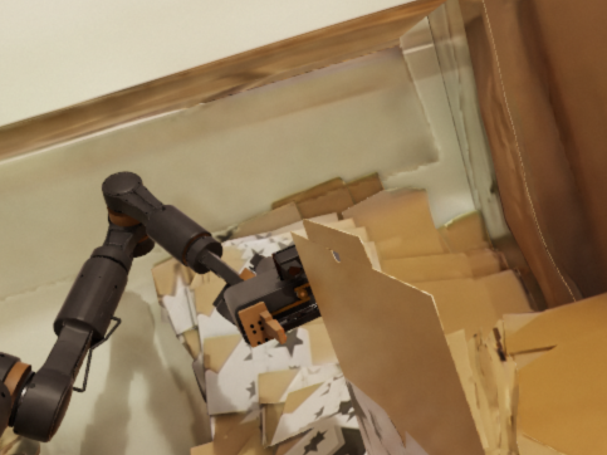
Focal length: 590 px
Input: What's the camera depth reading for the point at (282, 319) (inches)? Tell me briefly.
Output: Maybe 23.0 inches.
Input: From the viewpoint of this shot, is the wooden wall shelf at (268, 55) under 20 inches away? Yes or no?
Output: No.
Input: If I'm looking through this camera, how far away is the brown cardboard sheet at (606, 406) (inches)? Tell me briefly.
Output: Its depth is about 30.0 inches.
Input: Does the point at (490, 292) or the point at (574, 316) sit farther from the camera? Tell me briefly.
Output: The point at (490, 292) is farther.
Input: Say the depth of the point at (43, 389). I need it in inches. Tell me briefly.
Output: 27.9 inches from the camera.
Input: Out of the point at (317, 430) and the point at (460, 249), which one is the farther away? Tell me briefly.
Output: Looks like the point at (460, 249).
